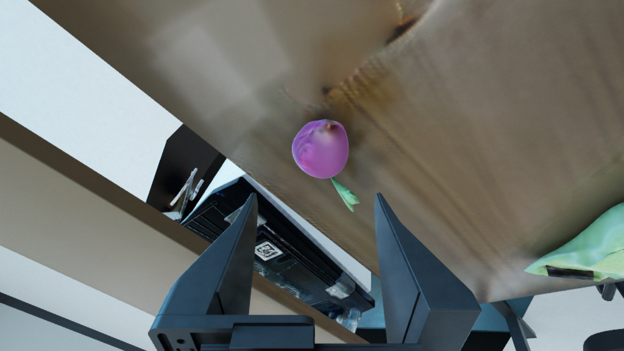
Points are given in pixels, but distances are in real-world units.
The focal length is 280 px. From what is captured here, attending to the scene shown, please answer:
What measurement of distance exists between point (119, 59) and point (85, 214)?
0.139 metres

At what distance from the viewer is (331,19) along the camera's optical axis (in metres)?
0.197

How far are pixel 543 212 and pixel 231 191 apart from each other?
18.60 inches

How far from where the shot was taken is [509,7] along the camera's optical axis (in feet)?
0.574

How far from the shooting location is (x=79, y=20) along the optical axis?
0.230 metres

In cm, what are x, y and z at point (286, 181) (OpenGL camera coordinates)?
(-2.9, -0.7, -31.3)

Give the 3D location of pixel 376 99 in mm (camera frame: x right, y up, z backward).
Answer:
(54, 63, -230)

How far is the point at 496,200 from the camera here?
0.279 metres

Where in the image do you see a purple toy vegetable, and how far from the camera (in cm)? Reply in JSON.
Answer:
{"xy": [320, 156], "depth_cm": 22.2}

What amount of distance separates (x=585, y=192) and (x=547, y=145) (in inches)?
2.87

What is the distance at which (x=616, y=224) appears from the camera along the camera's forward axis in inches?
9.44

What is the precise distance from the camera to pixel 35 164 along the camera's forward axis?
7.72 inches

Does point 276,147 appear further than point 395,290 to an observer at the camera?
Yes

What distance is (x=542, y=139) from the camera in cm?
22.8

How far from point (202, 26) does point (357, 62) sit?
0.407ft

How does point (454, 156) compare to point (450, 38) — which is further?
point (454, 156)

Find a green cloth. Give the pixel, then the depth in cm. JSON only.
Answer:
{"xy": [571, 260], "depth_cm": 27.5}

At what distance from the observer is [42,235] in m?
0.274

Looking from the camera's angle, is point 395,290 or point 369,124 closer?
point 395,290
